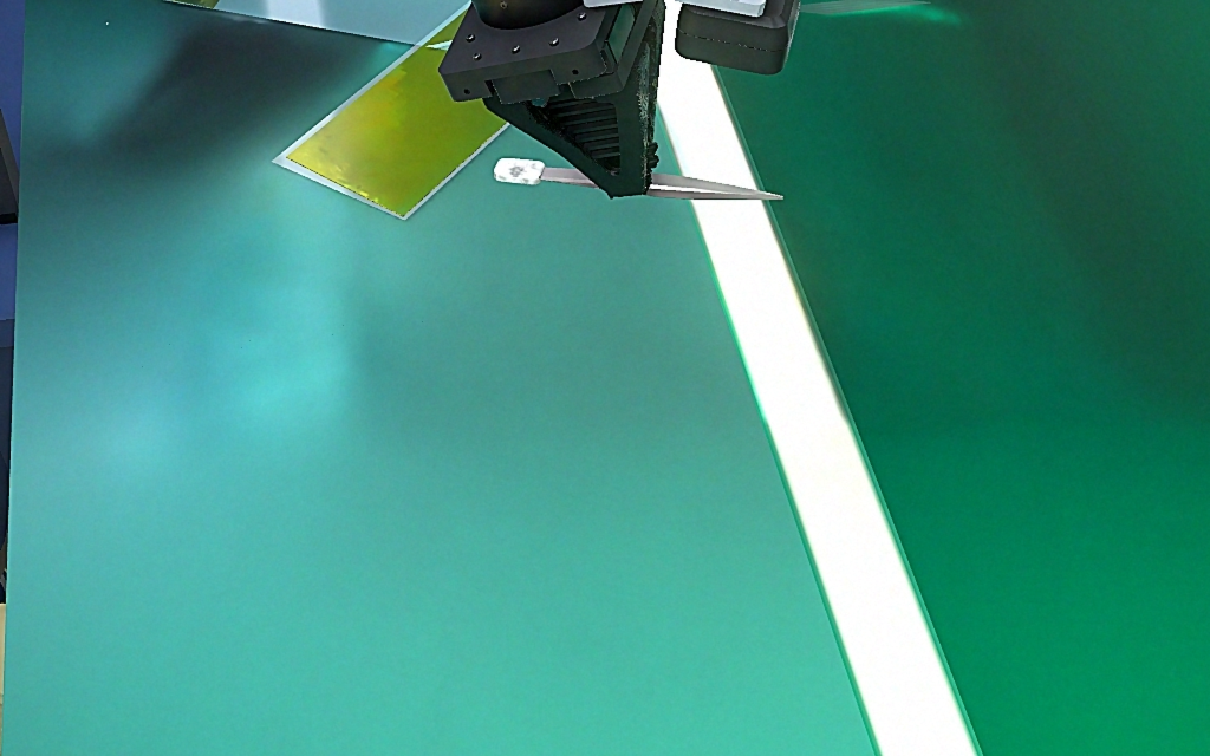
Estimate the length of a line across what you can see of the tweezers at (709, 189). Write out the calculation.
Actual size ~ 5.4 cm
Edges: (651, 184), (782, 197)
Apparent size = sqrt((782 - 651)**2 + (197 - 184)**2) = 132 px
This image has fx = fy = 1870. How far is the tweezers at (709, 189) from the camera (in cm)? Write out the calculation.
Depth = focal length * actual size / apparent size = 1870 * 5.4 / 132 = 76.5 cm
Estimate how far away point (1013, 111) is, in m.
0.942
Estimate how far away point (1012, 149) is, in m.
0.921
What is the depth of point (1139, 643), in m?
0.717
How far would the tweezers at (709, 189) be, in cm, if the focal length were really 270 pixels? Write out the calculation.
Depth = focal length * actual size / apparent size = 270 * 5.4 / 132 = 11.0 cm
